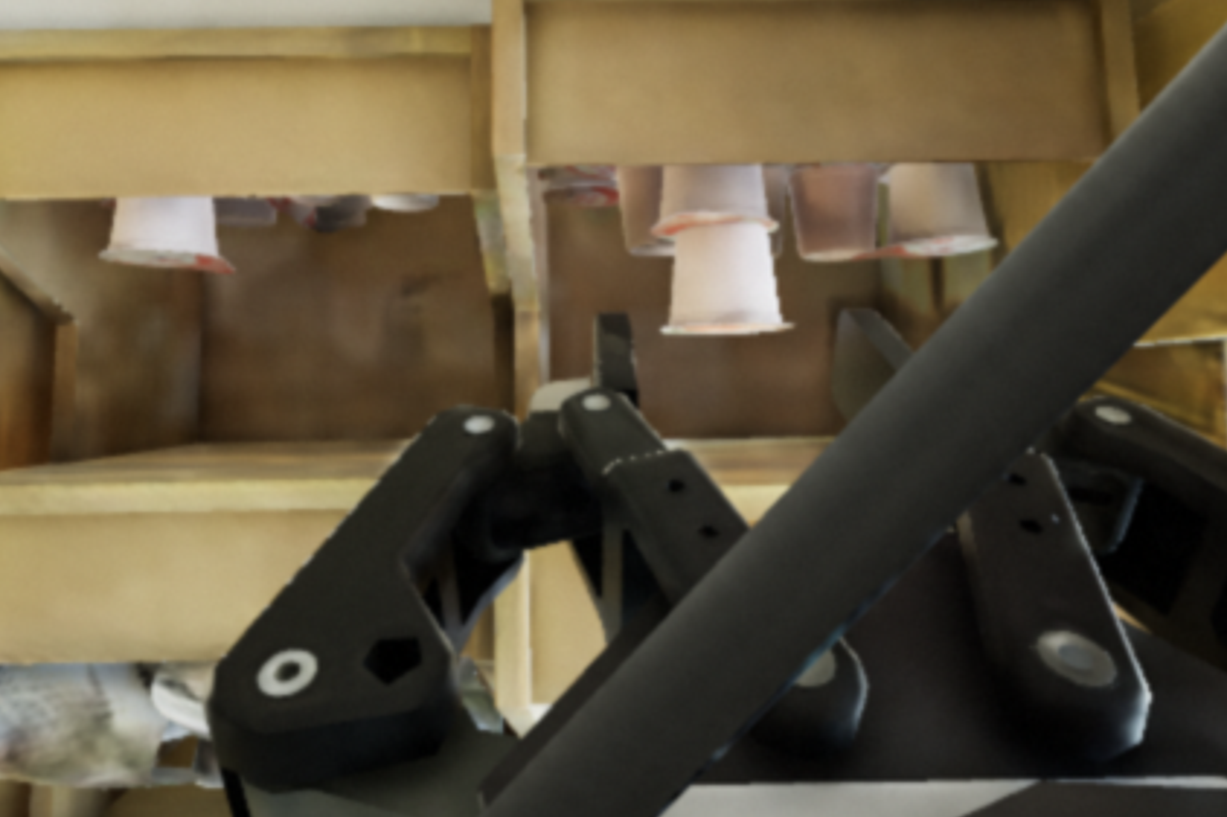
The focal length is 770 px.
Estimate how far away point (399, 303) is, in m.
0.367
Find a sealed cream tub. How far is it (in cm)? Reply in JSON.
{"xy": [952, 213], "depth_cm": 23.7}
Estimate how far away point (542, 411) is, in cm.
13.0
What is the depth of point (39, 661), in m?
0.207
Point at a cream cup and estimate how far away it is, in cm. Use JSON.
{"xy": [722, 277], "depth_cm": 19.9}
